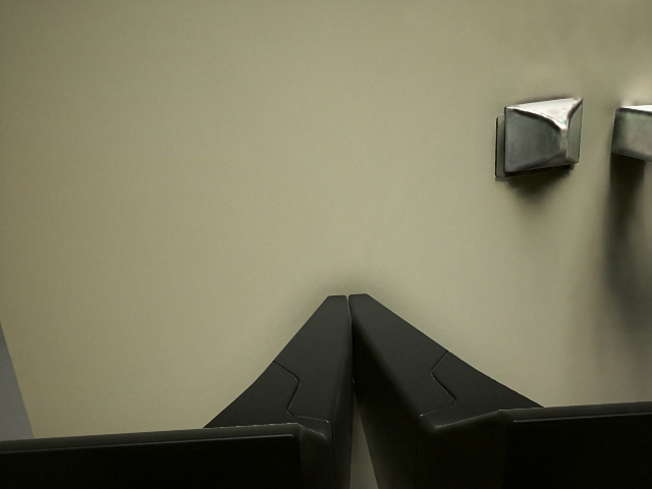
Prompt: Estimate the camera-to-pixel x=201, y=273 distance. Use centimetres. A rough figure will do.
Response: 11

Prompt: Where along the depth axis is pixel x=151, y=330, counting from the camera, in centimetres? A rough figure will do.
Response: 11

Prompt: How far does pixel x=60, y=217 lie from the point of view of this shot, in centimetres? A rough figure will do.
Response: 10

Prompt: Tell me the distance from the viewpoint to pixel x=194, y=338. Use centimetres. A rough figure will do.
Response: 11

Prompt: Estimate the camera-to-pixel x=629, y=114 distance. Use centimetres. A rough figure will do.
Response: 10

